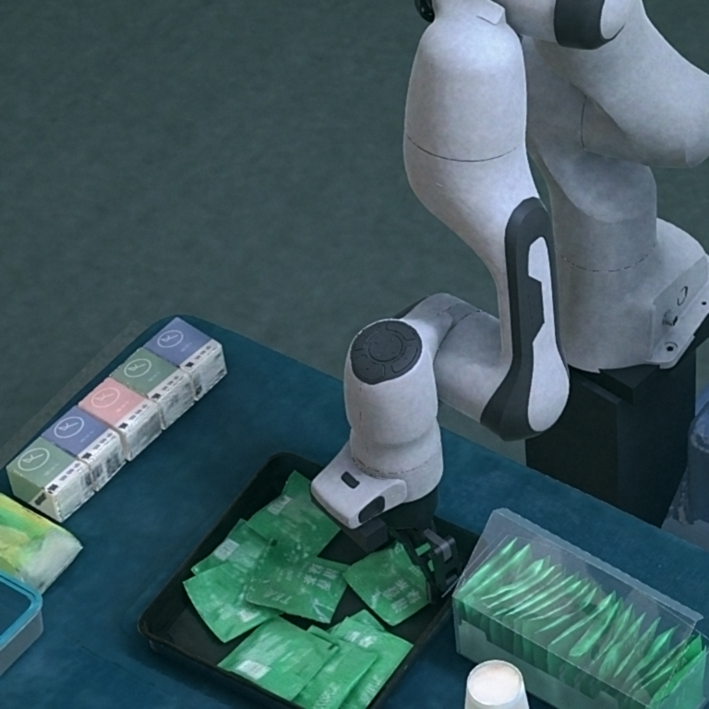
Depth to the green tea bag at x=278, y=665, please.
2.56 meters
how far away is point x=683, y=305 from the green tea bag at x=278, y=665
0.63 meters
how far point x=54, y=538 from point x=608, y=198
0.68 meters
